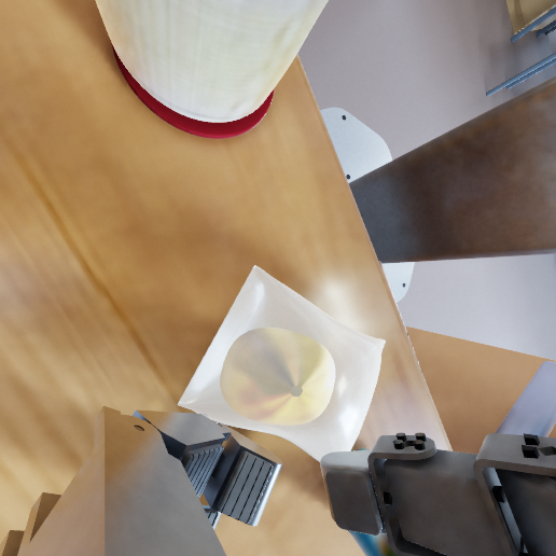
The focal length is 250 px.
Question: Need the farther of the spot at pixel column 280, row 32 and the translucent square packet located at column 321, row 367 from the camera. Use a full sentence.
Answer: Out of the spot at pixel column 280, row 32 and the translucent square packet located at column 321, row 367, the one further from the camera is the translucent square packet located at column 321, row 367.

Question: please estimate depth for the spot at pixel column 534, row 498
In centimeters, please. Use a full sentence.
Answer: Seen from the camera, the spot at pixel column 534, row 498 lies at a depth of 6.9 cm.

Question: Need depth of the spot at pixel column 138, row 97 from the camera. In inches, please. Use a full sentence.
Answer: The range from the camera to the spot at pixel column 138, row 97 is 4.5 in.

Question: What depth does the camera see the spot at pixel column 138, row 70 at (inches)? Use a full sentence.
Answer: The spot at pixel column 138, row 70 is at a depth of 3.8 in.

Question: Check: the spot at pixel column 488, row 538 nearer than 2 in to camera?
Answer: Nope

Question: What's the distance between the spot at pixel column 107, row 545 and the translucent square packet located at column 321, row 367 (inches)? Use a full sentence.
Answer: The vector from the spot at pixel column 107, row 545 to the translucent square packet located at column 321, row 367 has a length of 3.6 in.

